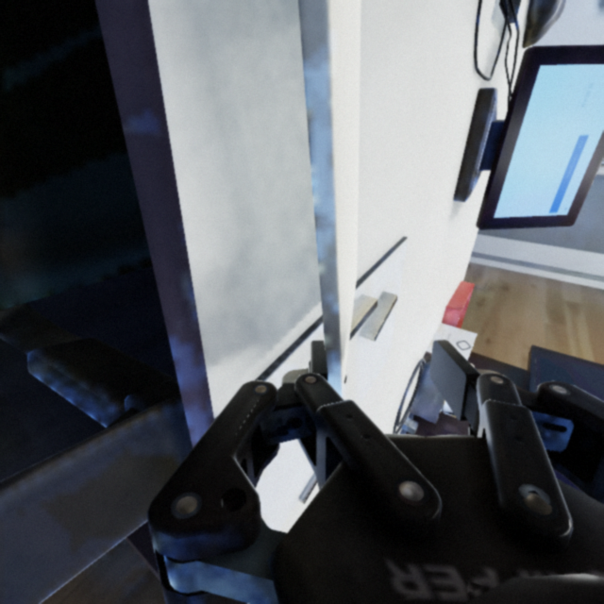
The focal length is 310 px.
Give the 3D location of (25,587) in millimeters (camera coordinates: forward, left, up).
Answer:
(160, 141, -146)

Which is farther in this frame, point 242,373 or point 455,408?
point 242,373

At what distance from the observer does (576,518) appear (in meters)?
0.067

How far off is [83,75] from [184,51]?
11.96 inches

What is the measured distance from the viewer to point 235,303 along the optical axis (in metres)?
0.159

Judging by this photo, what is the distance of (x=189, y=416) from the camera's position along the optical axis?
0.191 metres

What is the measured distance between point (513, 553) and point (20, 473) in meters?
0.202

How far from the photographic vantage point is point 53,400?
2.676 ft

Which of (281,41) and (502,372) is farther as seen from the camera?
(502,372)

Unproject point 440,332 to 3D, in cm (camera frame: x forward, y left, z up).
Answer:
(94.2, -41.4, -9.2)

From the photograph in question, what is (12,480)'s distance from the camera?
0.148 m

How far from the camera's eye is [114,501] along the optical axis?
0.196 meters

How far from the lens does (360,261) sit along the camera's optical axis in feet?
0.924

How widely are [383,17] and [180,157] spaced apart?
0.178m

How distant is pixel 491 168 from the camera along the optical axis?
21.24 inches

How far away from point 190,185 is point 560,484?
0.143 metres

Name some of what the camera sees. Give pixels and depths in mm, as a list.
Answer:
- white rectangular panel (329, 95): 87 mm
- black cables (510, 92): 596 mm

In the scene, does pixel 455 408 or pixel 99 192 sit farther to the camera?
pixel 99 192
